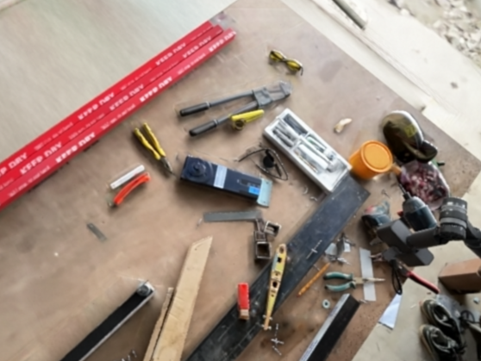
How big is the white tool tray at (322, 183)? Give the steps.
Physical size: about 33.3 cm
Edges: (274, 120), (340, 181)
Apparent size = sqrt((340 - 274)^2 + (181 - 120)^2) = 90 px
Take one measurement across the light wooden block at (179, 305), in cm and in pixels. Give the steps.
Physical size: about 9.2 cm
Edges: (163, 300), (192, 310)
Apparent size = sqrt((192 - 163)^2 + (310 - 300)^2) = 31 px
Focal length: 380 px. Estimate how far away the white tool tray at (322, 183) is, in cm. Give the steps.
Distance = focal length * physical size / apparent size = 380 * 33.3 / 90 = 140.6 cm
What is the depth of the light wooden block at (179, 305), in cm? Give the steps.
Distance = focal length * physical size / apparent size = 380 * 9.2 / 31 = 112.8 cm
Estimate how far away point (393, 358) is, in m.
2.062
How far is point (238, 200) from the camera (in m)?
1.358
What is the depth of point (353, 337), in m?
1.232
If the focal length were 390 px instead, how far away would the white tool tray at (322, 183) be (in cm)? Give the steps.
Distance = focal length * physical size / apparent size = 390 * 33.3 / 90 = 144.3 cm
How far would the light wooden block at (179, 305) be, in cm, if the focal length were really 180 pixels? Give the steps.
Distance = focal length * physical size / apparent size = 180 * 9.2 / 31 = 53.4 cm
